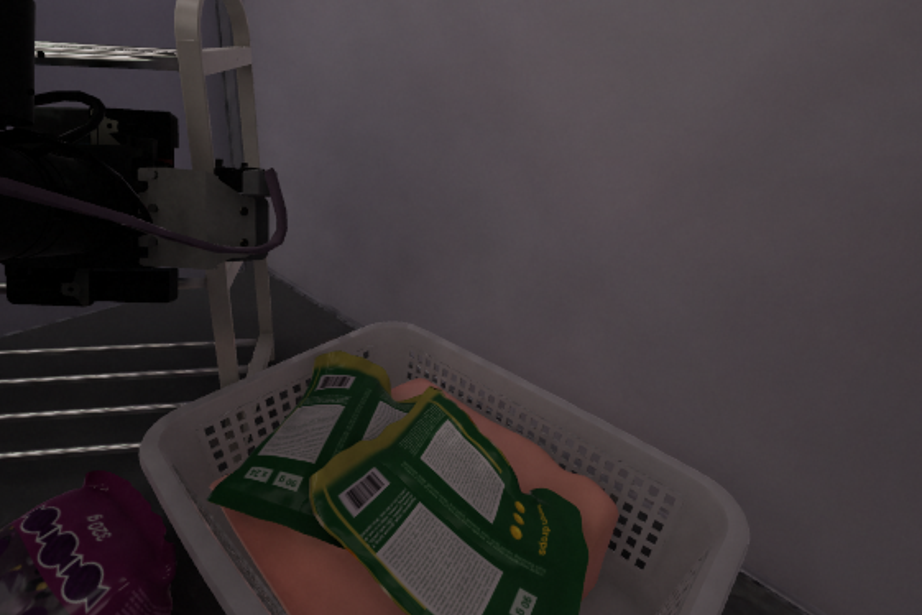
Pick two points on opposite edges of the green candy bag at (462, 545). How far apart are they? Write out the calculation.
Actual span ≈ 10.0 cm
Edges: (405, 613), (519, 481)
Span in the image = √((519 - 405)² + (613 - 481)²) = 174 px
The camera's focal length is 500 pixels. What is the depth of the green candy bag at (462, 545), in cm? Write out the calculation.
Distance from the camera = focal length · actual span / span in the image = 500 · 10.0 / 174 = 28.7 cm
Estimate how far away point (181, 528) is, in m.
0.30
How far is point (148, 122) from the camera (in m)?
0.32
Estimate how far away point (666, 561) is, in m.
0.35
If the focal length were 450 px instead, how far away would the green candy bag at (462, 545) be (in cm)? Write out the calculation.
Distance from the camera = focal length · actual span / span in the image = 450 · 10.0 / 174 = 25.9 cm
